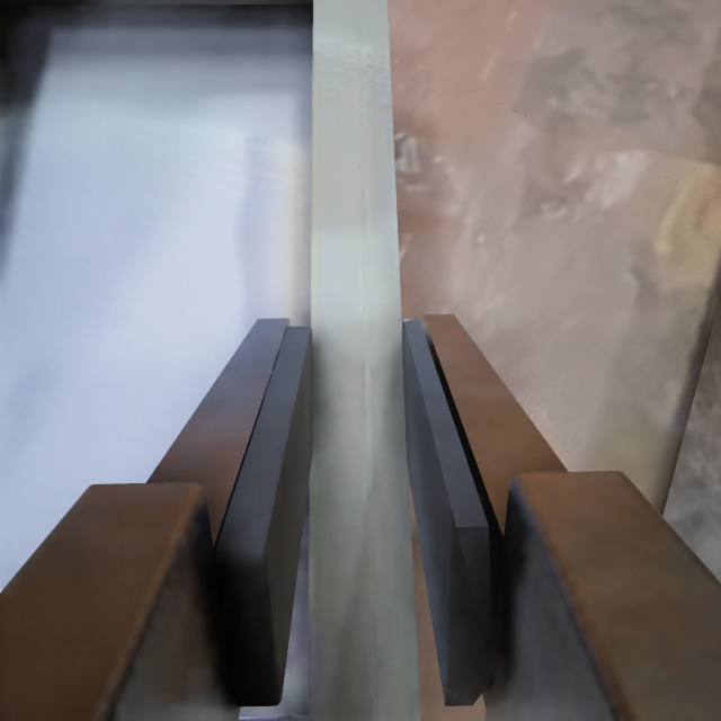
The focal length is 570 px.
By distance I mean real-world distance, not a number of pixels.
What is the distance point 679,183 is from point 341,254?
10.0cm

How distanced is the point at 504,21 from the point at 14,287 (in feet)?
0.444

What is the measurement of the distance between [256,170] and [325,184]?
0.021 meters

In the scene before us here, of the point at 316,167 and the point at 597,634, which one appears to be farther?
the point at 316,167

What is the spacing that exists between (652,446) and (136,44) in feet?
0.418

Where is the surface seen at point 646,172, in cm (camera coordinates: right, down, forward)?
(6.8, -4.5, 13.5)

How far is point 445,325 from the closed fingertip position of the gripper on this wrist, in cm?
1.4

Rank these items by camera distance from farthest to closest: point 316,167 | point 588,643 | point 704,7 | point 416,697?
point 704,7 > point 316,167 > point 416,697 > point 588,643

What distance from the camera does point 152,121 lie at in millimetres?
100

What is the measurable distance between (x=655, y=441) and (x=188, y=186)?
0.102m

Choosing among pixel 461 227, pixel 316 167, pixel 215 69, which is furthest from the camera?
pixel 461 227

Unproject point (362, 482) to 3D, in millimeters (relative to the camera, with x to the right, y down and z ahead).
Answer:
(0, 15, 69)

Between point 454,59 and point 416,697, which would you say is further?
point 454,59

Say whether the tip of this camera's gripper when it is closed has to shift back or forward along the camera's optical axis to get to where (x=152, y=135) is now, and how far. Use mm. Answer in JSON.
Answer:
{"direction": "forward", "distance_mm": 24}

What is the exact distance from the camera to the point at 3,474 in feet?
0.267

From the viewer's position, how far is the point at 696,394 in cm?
111.1

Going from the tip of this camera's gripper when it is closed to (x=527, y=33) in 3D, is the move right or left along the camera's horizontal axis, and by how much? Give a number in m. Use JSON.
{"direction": "right", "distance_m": 0.044}

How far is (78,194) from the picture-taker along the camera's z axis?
96 mm

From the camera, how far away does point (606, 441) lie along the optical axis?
11.5 cm

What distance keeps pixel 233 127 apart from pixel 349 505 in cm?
7.0

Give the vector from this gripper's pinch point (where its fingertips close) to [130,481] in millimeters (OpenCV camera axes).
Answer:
(-33, 16, 5)

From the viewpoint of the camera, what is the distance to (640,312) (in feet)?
0.407

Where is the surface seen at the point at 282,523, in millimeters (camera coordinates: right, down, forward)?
(-6, 12, 42)

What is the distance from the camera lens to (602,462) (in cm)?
11.4

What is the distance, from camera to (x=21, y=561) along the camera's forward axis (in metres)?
0.078

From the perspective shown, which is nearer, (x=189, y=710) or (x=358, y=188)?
(x=189, y=710)

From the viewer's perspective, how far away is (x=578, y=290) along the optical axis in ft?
0.413
